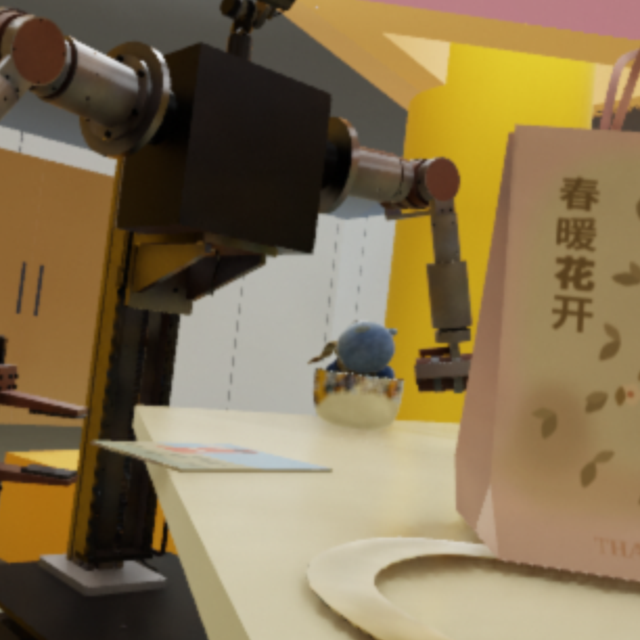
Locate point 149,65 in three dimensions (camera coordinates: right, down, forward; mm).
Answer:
(-248, -370, 1158)

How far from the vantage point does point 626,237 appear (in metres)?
0.410

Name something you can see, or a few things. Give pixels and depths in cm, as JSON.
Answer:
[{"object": "white canvas tote bag", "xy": [360, 601], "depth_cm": 28.1}, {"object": "blue plush toy", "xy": [375, 339], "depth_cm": 98.0}, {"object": "bowl", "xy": [356, 410], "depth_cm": 98.8}]

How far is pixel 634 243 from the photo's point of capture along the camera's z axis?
409 millimetres

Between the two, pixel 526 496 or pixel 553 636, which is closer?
pixel 553 636

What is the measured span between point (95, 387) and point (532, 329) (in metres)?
1.214

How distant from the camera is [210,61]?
3.982ft

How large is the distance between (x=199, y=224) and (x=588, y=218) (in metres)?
0.868

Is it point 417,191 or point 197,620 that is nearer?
point 197,620

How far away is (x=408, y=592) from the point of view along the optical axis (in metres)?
0.320

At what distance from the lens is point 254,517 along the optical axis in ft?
1.349

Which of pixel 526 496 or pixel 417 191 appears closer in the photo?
pixel 526 496

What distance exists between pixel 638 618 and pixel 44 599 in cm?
117.9

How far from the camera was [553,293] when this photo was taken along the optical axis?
406 mm

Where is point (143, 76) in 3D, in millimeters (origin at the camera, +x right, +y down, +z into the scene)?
(-255, -352, 1149)

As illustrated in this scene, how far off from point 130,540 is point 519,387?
49.18 inches

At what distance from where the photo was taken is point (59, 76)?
41.00 inches

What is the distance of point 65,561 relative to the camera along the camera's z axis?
1482mm
